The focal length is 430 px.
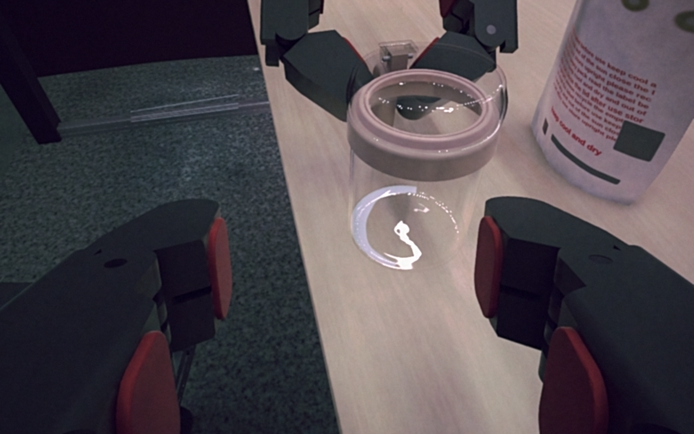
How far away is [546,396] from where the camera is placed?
104mm

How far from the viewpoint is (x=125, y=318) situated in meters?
0.09

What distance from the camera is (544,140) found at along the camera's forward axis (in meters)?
0.34

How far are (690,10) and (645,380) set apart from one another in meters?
0.23

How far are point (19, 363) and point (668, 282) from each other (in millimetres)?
143

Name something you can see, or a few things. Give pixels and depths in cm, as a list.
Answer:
- clear glass jar (406, 192): 21.4 cm

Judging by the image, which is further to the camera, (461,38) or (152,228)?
(461,38)

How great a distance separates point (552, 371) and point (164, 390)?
8.9 centimetres

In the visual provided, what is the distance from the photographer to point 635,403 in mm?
72

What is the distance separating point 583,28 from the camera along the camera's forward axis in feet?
0.92

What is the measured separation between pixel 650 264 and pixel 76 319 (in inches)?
5.62

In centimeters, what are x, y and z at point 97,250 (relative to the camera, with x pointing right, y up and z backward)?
(-7.4, -1.0, -12.8)

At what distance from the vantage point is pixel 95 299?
10.1 cm

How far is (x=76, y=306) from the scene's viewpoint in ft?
0.32

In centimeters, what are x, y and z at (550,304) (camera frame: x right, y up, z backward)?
(6.0, -2.6, -12.7)

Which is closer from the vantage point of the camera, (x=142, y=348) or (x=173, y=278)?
(x=142, y=348)

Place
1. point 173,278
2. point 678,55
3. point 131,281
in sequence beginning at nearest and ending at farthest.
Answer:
1. point 131,281
2. point 173,278
3. point 678,55

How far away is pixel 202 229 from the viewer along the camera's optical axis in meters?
0.15
